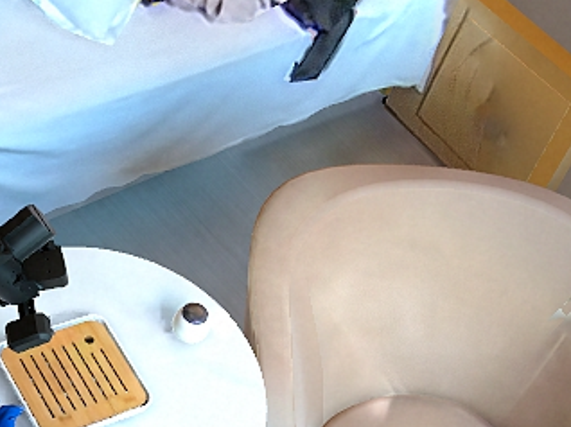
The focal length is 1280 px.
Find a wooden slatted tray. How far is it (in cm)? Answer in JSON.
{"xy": [60, 341], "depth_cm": 215.8}
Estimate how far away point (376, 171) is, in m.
2.512
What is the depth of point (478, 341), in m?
2.722
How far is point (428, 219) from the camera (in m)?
2.566
